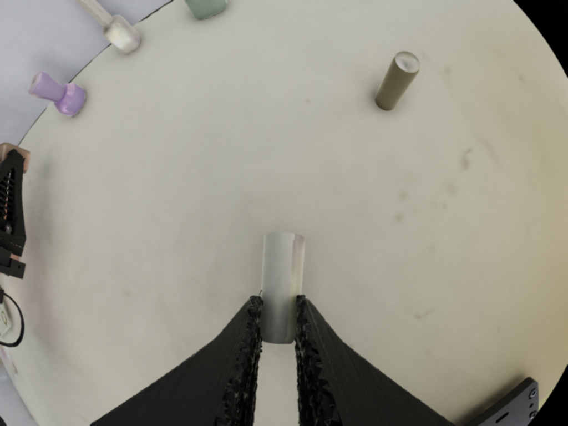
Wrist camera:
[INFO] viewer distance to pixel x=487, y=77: 6.1in.
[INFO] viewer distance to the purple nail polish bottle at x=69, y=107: 7.1in.
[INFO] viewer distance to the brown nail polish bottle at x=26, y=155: 6.1in.
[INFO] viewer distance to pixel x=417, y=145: 6.3in.
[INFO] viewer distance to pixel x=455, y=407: 5.8in.
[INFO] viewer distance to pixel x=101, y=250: 7.3in.
